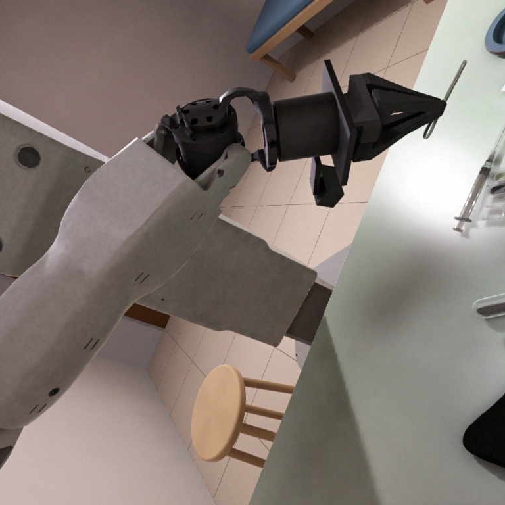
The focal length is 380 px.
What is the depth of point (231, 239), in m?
0.632
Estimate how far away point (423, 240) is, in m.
0.502
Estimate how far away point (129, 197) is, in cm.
32.7
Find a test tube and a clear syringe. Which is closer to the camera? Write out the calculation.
Test tube: at (498, 306), depth ≈ 37.3 cm
Clear syringe: at (482, 178), depth ≈ 45.3 cm
Compare the depths: 37.3 < 45.3
Closer: test tube
